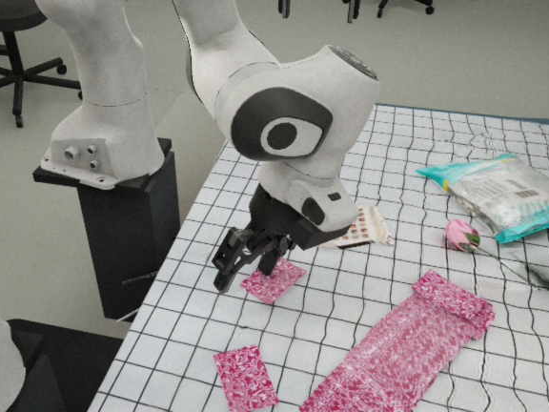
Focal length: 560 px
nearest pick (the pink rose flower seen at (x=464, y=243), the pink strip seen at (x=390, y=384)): The pink strip
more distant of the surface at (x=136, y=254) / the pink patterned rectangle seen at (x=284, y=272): The surface at (x=136, y=254)
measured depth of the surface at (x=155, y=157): 1000 mm
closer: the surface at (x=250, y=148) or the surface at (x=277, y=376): The surface at (x=250, y=148)
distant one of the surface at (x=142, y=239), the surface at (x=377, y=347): The surface at (x=142, y=239)
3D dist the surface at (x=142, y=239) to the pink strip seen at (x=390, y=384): 557 mm
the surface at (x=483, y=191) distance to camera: 949 mm
